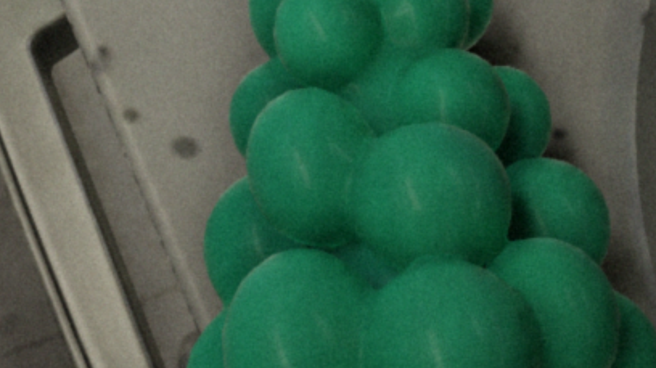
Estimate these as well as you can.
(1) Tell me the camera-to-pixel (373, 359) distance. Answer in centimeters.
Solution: 8.2 centimeters
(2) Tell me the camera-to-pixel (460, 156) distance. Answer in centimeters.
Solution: 8.8 centimeters
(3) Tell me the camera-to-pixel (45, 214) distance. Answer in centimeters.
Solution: 25.6 centimeters
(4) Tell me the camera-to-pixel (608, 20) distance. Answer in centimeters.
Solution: 12.8 centimeters
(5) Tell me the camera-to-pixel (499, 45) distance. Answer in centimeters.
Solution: 12.8 centimeters
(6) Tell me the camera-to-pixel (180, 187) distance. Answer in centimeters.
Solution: 12.4 centimeters
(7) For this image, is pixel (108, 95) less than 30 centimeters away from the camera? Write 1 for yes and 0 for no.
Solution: 1
